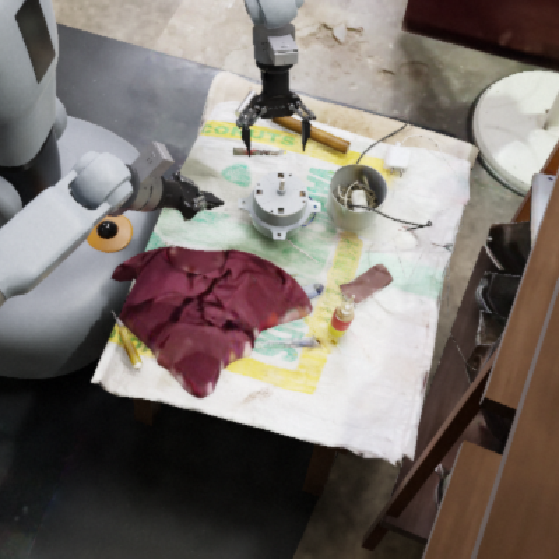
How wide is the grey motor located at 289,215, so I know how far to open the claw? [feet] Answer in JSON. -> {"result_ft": 0.3}
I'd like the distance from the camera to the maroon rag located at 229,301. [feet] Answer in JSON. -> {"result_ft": 6.1}
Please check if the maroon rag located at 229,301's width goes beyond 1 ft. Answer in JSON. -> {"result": false}
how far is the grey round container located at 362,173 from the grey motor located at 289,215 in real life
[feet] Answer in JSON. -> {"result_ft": 0.6}
